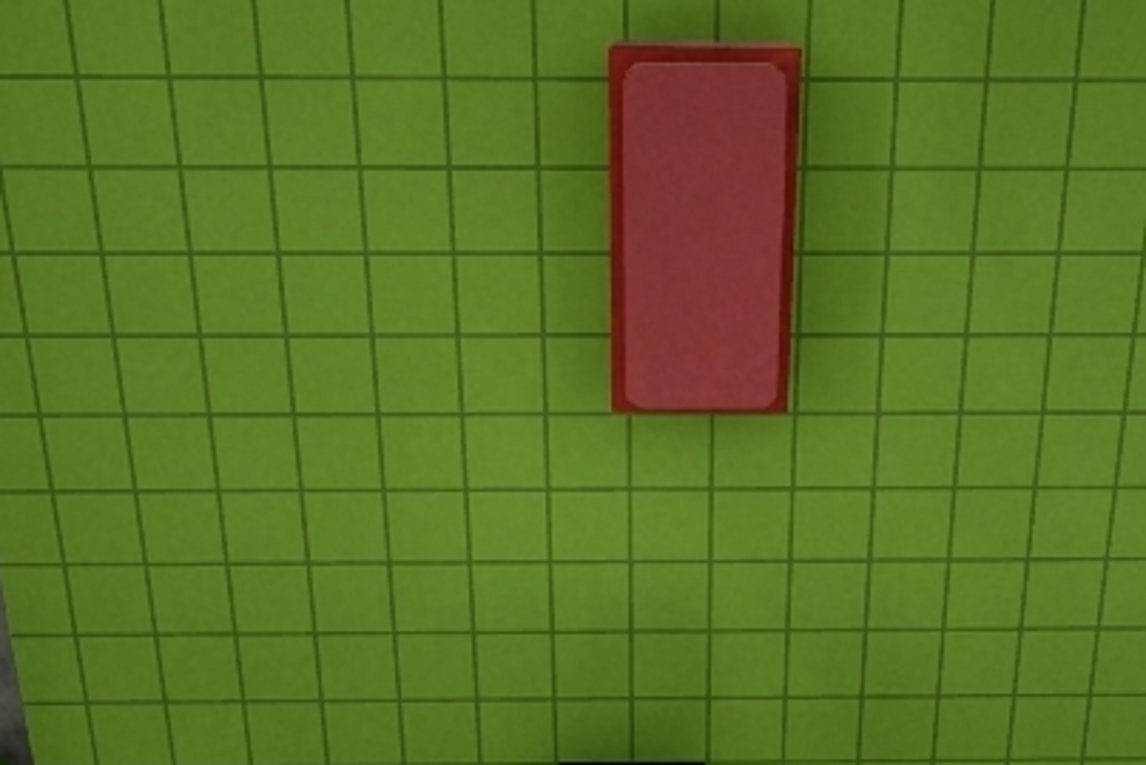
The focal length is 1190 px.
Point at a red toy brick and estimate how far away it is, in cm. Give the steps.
Pixel: (692, 354)
Edges: (705, 43), (705, 412)
Size in the image = 412 - 43 = 369 px
True size: about 6.2 cm
Depth = focal length * true size / size in the image = 1190 * 6.2 / 369 = 20.0 cm
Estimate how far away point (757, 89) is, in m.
0.192
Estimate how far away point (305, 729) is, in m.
0.253
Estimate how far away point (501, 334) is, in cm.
22.8
